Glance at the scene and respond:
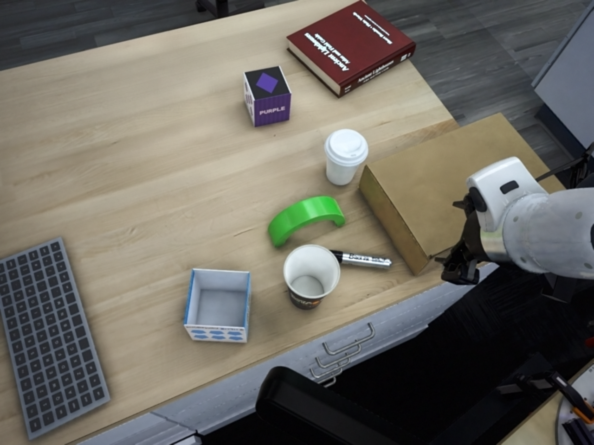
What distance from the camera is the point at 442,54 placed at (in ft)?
7.825

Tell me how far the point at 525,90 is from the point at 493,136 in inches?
67.31

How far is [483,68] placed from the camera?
7.722 feet

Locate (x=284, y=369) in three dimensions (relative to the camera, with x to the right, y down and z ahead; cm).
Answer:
(-0.9, 11.1, 33.6)

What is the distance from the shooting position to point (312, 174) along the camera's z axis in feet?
2.971

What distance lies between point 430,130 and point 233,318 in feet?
1.941

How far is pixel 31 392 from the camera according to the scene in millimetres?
661

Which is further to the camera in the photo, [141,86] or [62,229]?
[141,86]

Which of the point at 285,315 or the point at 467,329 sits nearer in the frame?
the point at 285,315

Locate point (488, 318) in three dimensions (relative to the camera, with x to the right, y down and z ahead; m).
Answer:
(0.736, 0.370, 1.702)

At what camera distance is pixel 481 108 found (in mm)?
2215

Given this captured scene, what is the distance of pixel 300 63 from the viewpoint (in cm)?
105.3

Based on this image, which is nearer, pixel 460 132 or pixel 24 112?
pixel 460 132

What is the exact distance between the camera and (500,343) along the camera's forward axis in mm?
1659

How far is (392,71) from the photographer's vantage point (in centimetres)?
106.1

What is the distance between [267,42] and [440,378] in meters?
1.261

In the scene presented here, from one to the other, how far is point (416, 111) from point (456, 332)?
0.998 meters

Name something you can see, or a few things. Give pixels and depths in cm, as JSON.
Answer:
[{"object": "dark red book", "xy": [334, 41], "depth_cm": 104.2}, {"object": "keyboard", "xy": [28, 283], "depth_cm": 73.8}, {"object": "green arch block", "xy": [278, 225], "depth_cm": 79.9}, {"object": "silver cylinder", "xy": [365, 260], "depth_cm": 80.0}, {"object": "paper cup", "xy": [309, 271], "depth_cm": 78.1}]
